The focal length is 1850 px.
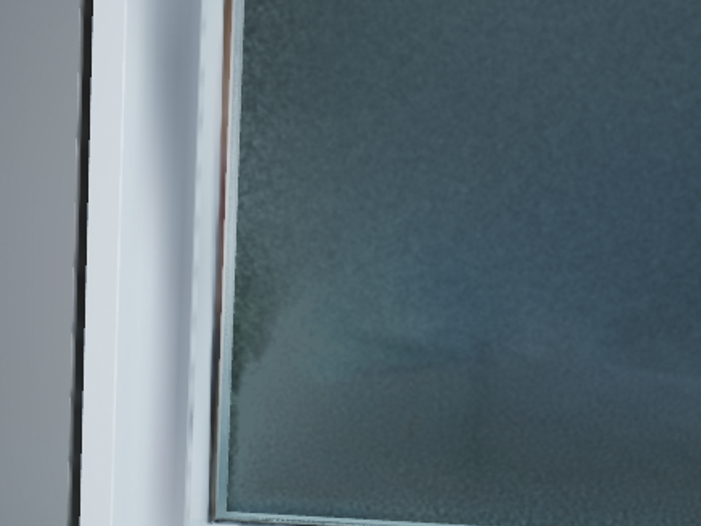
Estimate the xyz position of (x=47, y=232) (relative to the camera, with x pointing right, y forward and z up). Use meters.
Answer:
(-0.231, 1.408, 0.023)

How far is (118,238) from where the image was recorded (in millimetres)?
1407

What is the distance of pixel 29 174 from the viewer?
1.403 m

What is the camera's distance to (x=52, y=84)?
4.575 ft

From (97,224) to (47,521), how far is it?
236 mm

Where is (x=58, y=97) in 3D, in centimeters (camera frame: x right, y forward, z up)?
(-22.0, 139.5, 12.5)

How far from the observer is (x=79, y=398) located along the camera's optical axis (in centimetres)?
146.0

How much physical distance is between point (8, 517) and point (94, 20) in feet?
1.277

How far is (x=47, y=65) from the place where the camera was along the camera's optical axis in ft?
4.570

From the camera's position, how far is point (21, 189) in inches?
55.32

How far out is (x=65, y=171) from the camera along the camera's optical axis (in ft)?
4.599

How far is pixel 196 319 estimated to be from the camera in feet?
4.753

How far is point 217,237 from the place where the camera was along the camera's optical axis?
1.440 meters

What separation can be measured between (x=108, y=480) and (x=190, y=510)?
7.6 cm

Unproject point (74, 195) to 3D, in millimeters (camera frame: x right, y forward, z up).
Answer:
(-209, 1403, 51)
